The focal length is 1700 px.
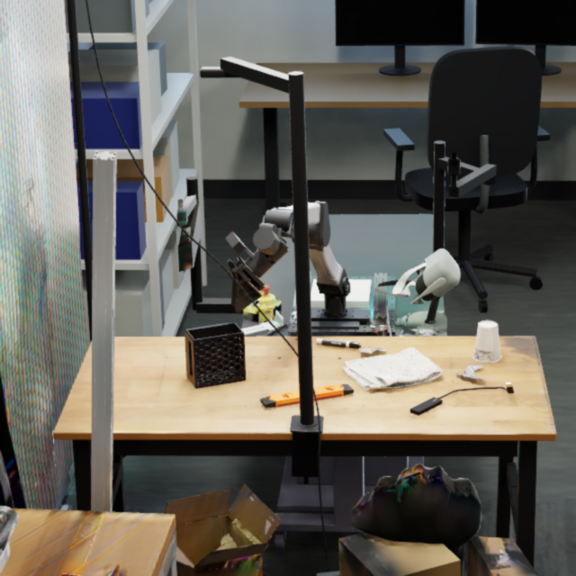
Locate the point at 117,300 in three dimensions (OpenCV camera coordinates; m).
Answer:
(-0.630, 0.045, 6.280)

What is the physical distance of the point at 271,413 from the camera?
4.150 m

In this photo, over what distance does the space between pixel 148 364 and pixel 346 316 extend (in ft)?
2.195

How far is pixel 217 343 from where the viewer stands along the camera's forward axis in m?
4.274

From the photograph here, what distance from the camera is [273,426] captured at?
13.398ft

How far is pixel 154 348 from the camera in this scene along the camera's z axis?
14.924 ft

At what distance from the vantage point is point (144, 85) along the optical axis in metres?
5.931

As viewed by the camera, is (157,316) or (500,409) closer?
(500,409)

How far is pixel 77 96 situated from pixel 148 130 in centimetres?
52.7

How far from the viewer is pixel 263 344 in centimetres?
456.0

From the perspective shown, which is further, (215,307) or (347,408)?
(215,307)

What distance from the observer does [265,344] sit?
456.0cm

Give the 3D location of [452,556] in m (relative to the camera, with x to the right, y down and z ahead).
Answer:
(0.347, 0.568, 3.596)

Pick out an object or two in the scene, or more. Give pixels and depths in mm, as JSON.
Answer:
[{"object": "orange spirit level", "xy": [266, 401], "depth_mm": 4180}, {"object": "black pen holder", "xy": [208, 346], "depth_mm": 4344}, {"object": "white paper cup", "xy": [490, 350], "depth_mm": 4399}, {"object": "white cloth", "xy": [411, 363], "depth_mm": 4374}]

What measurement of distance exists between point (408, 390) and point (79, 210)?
88.41 inches

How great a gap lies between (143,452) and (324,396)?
1.544ft

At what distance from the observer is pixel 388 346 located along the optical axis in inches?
178.08
